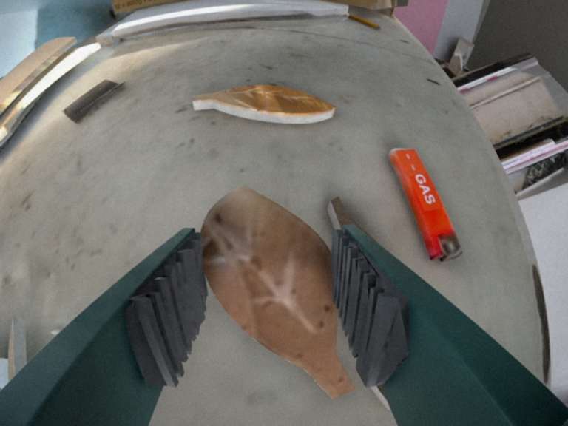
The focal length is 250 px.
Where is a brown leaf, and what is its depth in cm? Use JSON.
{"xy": [245, 268], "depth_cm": 7.6}
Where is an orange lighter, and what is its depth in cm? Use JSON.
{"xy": [432, 224], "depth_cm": 13.3}
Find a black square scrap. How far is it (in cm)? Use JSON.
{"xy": [98, 91], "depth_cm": 21.9}
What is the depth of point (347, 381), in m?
0.074
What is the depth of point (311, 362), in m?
0.074
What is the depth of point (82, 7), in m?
0.351
